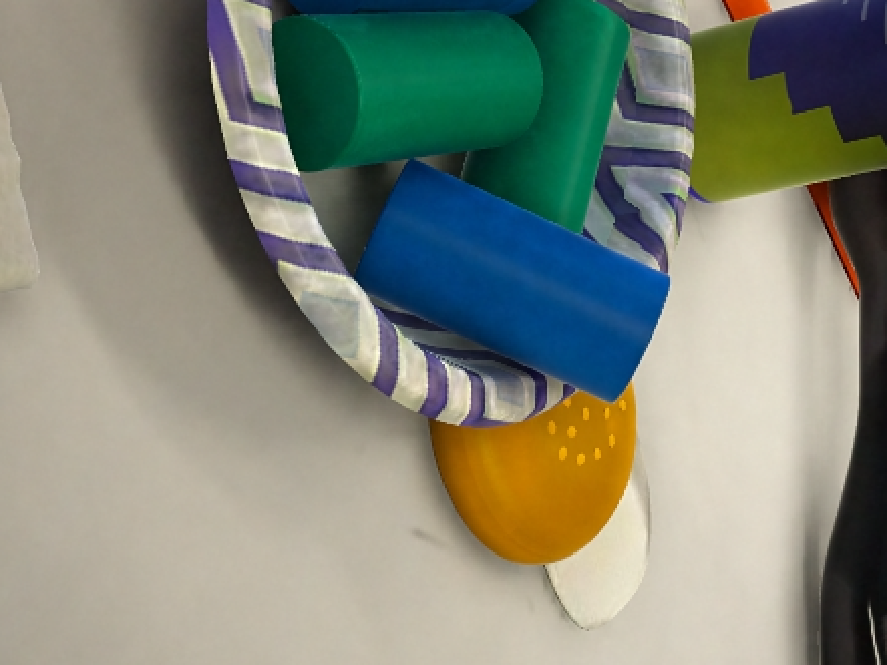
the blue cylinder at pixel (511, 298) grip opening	2.9 cm
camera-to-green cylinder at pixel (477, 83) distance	35.2 cm
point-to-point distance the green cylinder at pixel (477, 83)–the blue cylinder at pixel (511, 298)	4.4 cm
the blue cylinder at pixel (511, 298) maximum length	5.9 cm
